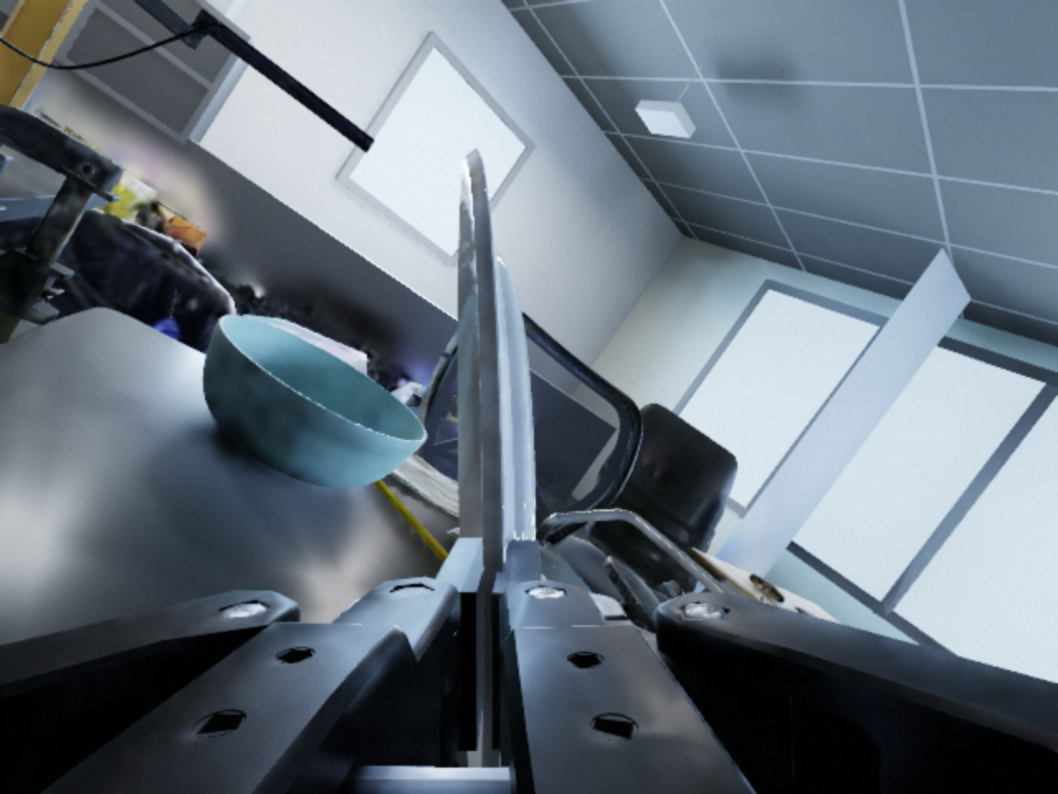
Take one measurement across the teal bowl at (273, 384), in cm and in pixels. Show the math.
True span ≈ 14.6 cm
Edge pixels: (205, 355), (398, 466)
Span in the image = √((398 - 205)² + (466 - 355)²) = 223 px
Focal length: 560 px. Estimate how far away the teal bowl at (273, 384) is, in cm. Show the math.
Distance = focal length × true span / span in the image = 560 × 14.6 / 223 = 36.7 cm
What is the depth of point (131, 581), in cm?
23.0
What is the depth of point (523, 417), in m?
0.120
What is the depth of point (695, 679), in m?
0.060
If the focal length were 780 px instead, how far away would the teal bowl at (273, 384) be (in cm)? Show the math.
Distance = focal length × true span / span in the image = 780 × 14.6 / 223 = 51.1 cm
